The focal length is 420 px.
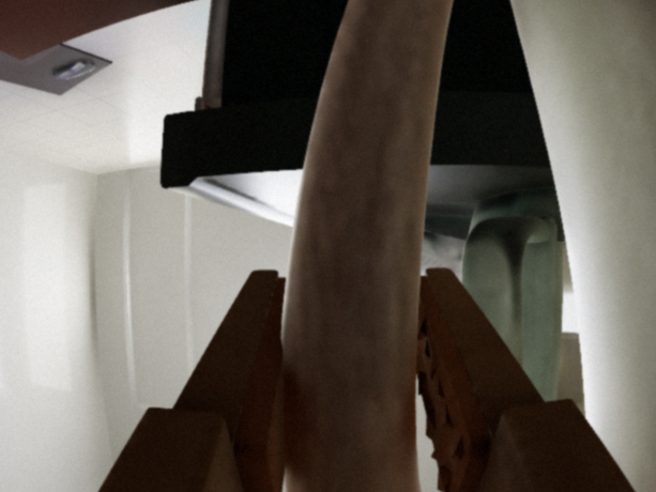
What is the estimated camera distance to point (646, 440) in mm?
51

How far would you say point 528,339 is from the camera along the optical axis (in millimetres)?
220

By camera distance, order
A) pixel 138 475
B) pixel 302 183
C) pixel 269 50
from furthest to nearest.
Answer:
pixel 269 50
pixel 302 183
pixel 138 475

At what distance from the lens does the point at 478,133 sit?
0.594 feet

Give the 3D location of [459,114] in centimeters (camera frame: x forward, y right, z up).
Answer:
(18.3, 6.1, 6.1)

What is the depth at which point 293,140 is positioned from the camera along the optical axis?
0.641 ft

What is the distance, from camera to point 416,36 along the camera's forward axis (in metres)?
0.044

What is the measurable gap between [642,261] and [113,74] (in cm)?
187.3

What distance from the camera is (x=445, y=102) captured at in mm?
184

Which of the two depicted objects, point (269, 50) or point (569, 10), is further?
point (269, 50)

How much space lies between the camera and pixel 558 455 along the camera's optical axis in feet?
0.082

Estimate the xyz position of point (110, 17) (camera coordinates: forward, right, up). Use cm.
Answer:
(18.7, -11.9, 12.7)

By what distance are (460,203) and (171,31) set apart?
1.324 m

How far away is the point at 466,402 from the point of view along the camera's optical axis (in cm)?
3.7

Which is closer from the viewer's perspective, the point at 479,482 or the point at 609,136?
the point at 479,482

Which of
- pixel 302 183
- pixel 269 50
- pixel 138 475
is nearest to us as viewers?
pixel 138 475

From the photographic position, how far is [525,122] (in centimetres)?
17.7

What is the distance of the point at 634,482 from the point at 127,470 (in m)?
0.080

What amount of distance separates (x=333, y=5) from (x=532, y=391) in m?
0.254

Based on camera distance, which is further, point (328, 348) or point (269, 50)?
point (269, 50)

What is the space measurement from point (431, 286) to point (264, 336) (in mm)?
26

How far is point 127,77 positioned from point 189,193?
1686 mm

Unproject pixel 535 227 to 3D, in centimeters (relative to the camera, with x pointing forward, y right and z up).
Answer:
(19.4, 10.5, 1.0)
